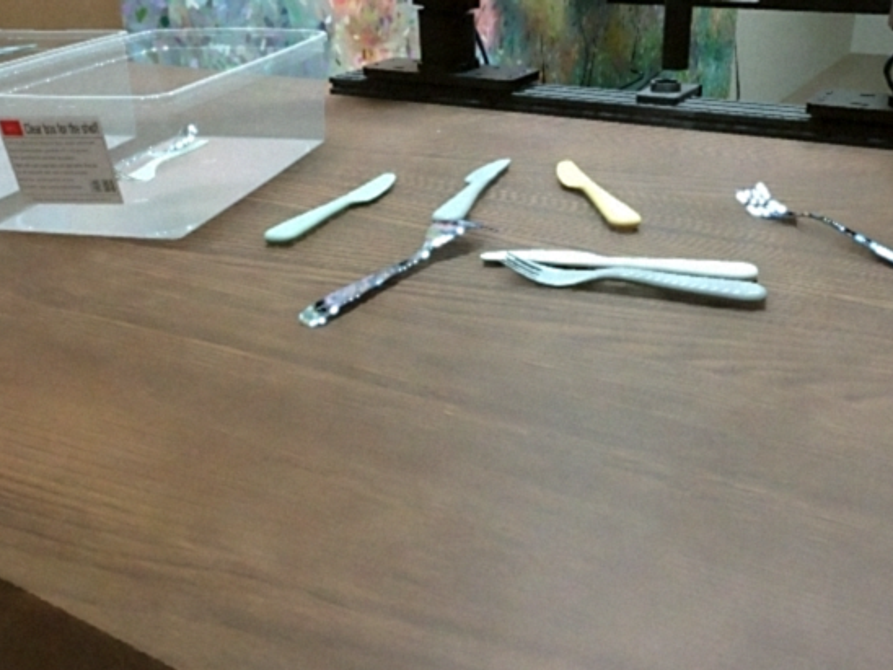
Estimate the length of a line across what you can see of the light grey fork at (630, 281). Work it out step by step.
Physical size ≈ 15.4 cm
Opposite edges: (506, 266), (765, 299)
Size in pixels = √((765 − 506)² + (299 − 266)²) = 261 px
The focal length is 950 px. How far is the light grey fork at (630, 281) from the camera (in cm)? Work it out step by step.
Depth = focal length × physical size ÷ size in pixels = 950 × 15.4 ÷ 261 = 56.1 cm
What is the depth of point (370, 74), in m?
1.078
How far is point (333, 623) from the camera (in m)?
0.320
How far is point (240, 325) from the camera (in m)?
0.538
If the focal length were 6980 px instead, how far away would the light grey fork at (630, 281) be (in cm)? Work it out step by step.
Depth = focal length × physical size ÷ size in pixels = 6980 × 15.4 ÷ 261 = 411.8 cm
